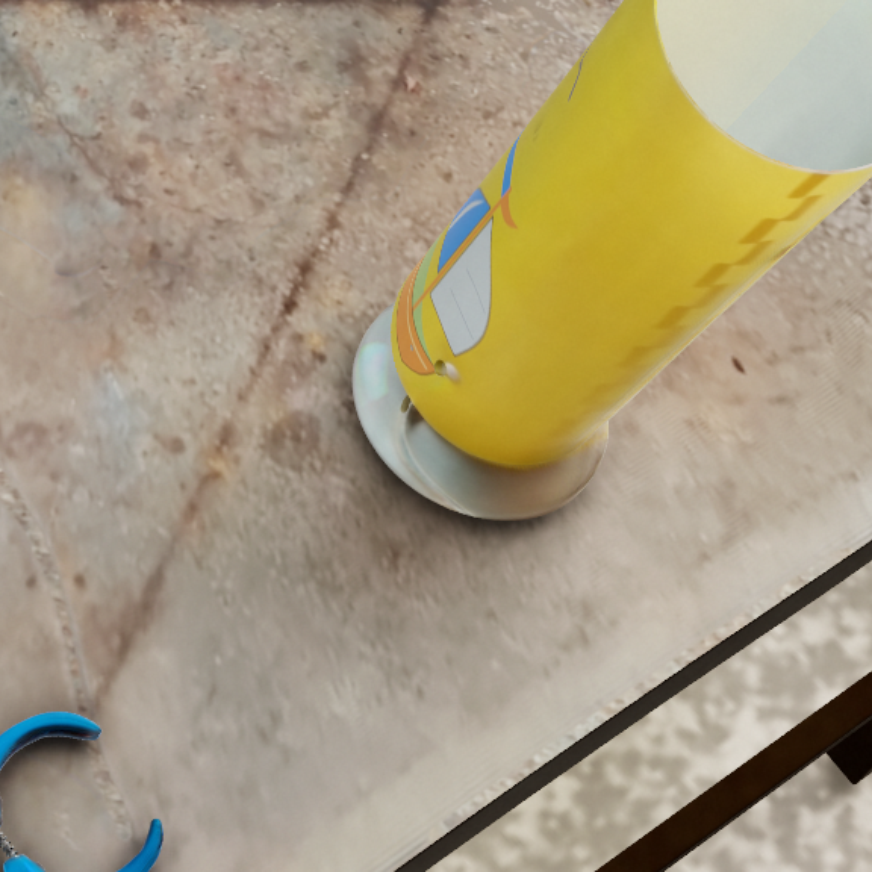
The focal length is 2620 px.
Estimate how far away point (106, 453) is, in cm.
95.0
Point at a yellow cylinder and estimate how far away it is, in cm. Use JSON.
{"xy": [736, 144], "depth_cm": 74.2}
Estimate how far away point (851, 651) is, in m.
1.96
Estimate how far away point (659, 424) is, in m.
1.01
